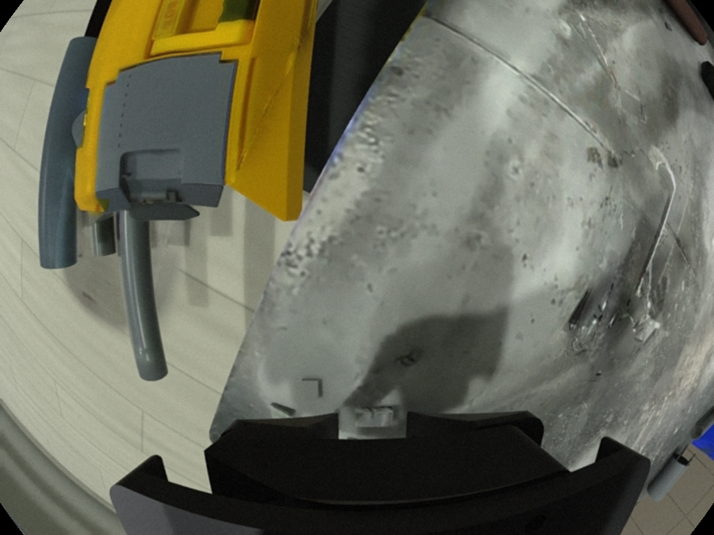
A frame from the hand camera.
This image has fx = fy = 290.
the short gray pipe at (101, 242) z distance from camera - 0.242 meters
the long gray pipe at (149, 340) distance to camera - 0.266 meters
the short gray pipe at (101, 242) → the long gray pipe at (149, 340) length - 0.125 meters
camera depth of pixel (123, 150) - 0.173 meters
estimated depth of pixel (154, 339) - 0.272 meters
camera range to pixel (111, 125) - 0.167 meters
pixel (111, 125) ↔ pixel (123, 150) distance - 0.032 meters
